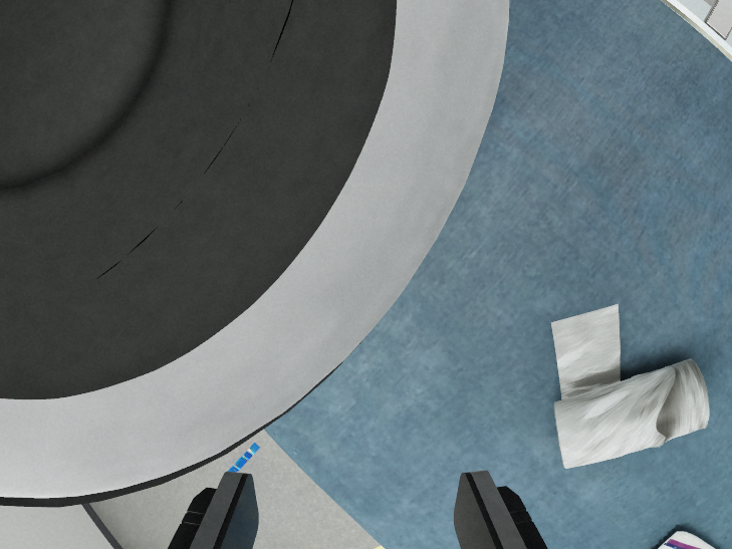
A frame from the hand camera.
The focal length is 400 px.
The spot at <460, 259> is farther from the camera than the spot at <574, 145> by 2.4 inches.
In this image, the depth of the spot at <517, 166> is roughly 13.4 inches.
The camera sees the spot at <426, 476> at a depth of 16.8 inches.
